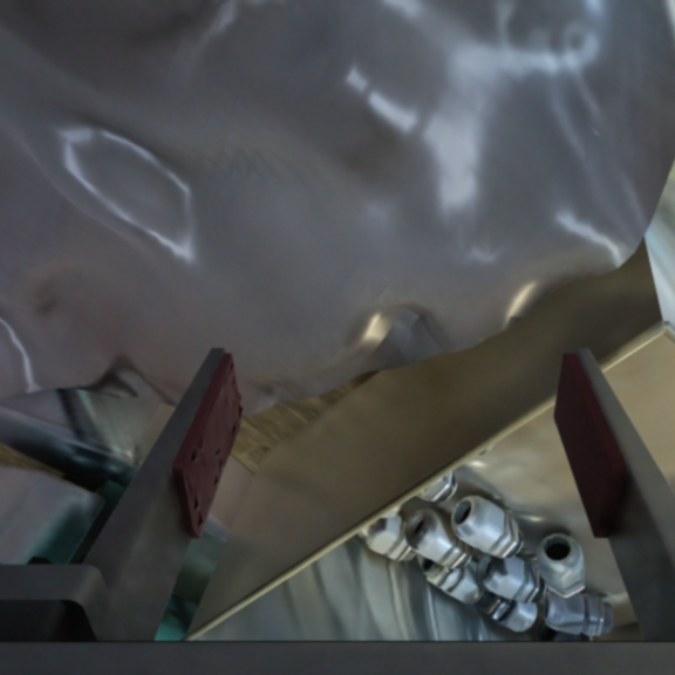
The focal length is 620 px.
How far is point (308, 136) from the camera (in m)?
0.229
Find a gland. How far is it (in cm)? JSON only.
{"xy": [448, 551], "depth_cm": 41.6}
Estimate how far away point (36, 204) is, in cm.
30.4
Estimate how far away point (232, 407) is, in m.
0.158
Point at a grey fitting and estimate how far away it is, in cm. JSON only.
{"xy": [568, 557], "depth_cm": 39.8}
